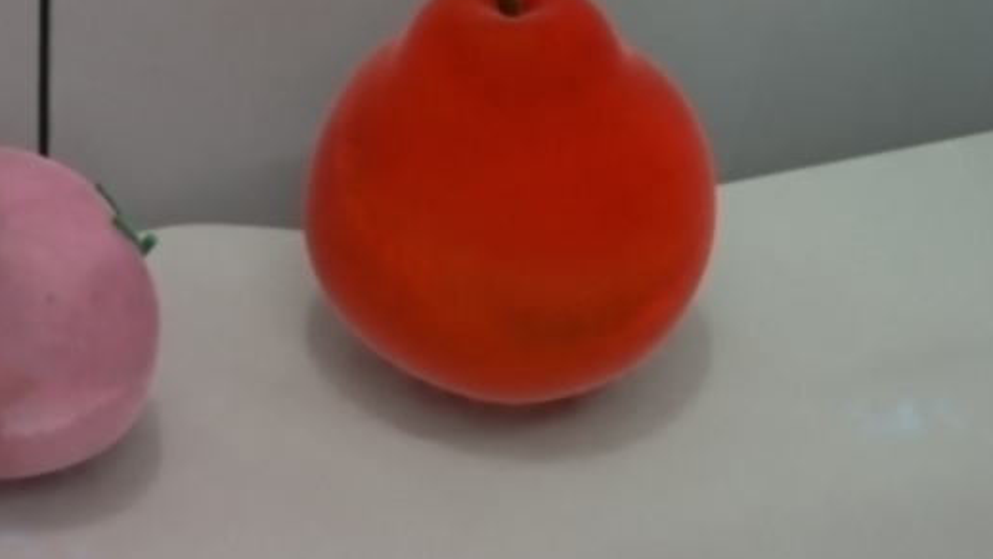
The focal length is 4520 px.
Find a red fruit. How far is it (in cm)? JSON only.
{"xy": [467, 175], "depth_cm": 90.4}
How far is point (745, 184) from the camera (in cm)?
102.8
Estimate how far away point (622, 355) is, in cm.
92.1
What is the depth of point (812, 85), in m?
1.064
